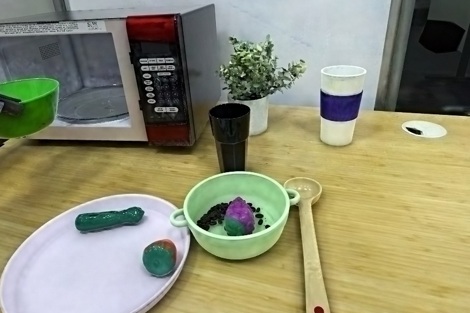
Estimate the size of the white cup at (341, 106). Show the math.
Actual size ≈ 17.4 cm
Opposite edges: (341, 145), (343, 65)
Size in the image = √((343 − 341)² + (145 − 65)²) = 80 px
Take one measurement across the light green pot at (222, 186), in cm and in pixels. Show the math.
Actual size ≈ 15.3 cm
Opposite edges: (192, 189), (279, 236)
Size in the image = √((279 − 192)² + (236 − 189)²) = 99 px
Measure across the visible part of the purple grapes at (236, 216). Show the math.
Actual size ≈ 4.4 cm
Opposite edges: (224, 216), (254, 216)
Size in the image = 254 − 224 = 30 px
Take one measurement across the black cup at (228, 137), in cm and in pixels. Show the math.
Actual size ≈ 6.3 cm
Opposite edges: (214, 139), (248, 136)
Size in the image = √((248 − 214)² + (139 − 136)²) = 34 px
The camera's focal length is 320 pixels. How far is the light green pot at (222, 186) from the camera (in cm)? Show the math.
Distance = focal length × actual size ÷ size in the image = 320 × 15.3 ÷ 99 = 49.5 cm
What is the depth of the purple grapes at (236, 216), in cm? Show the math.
Distance = focal length × actual size ÷ size in the image = 320 × 4.4 ÷ 30 = 46.9 cm
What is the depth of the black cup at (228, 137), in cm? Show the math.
Distance = focal length × actual size ÷ size in the image = 320 × 6.3 ÷ 34 = 59.3 cm
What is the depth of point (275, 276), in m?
0.416
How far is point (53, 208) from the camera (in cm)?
57.3
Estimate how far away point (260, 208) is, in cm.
53.2
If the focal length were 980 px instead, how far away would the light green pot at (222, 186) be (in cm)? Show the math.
Distance = focal length × actual size ÷ size in the image = 980 × 15.3 ÷ 99 = 151.5 cm
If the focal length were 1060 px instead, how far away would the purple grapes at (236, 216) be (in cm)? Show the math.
Distance = focal length × actual size ÷ size in the image = 1060 × 4.4 ÷ 30 = 155.5 cm
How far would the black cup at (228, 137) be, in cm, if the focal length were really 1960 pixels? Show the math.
Distance = focal length × actual size ÷ size in the image = 1960 × 6.3 ÷ 34 = 363.2 cm
